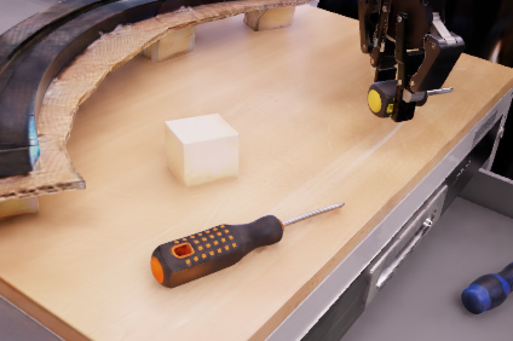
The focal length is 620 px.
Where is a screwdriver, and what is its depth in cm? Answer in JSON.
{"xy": [381, 96], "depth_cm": 57.8}
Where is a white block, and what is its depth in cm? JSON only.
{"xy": [202, 140], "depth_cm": 53.2}
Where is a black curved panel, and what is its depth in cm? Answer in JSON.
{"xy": [41, 90], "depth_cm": 52.4}
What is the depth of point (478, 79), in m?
0.86
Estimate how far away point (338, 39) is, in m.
0.93
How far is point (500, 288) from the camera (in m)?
0.75
